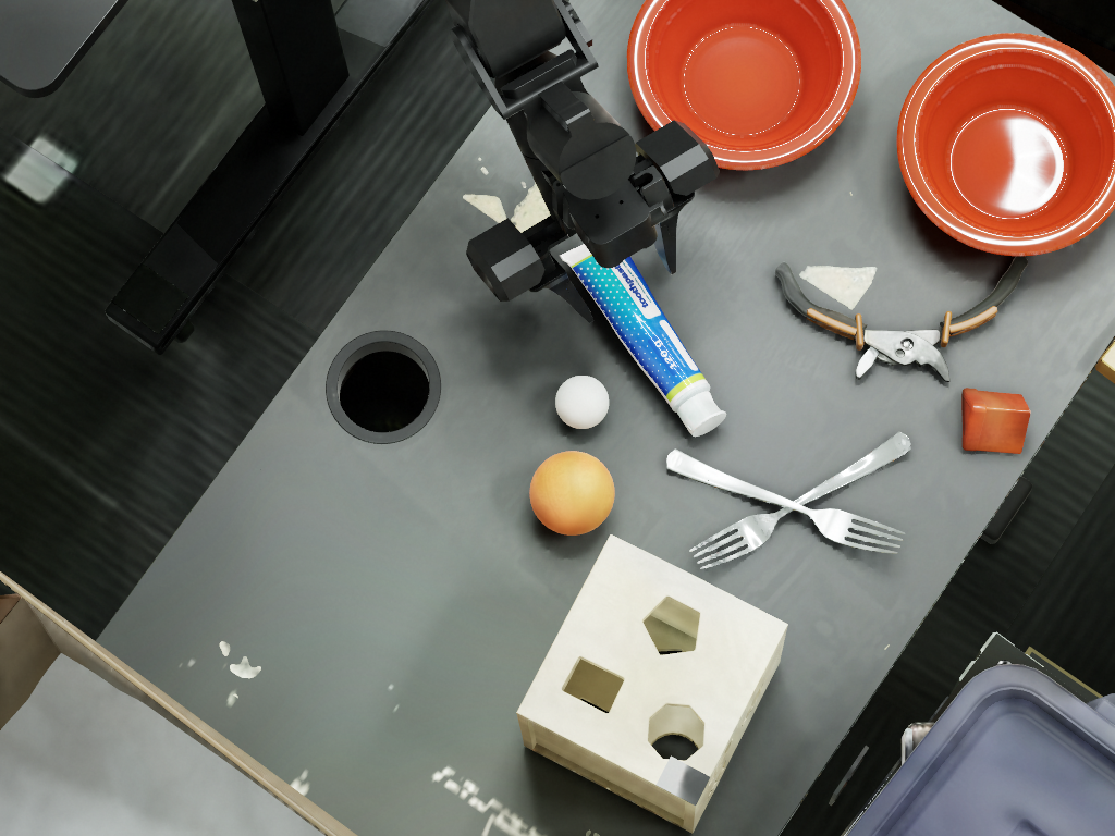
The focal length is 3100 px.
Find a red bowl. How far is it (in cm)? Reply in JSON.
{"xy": [1002, 161], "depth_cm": 237.7}
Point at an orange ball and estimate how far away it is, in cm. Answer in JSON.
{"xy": [558, 488], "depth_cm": 226.0}
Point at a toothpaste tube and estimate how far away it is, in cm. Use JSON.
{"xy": [678, 389], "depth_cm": 230.5}
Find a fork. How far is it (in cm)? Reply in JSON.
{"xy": [832, 530], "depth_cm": 230.0}
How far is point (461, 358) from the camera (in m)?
2.349
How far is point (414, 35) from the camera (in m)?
3.205
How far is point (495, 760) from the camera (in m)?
2.270
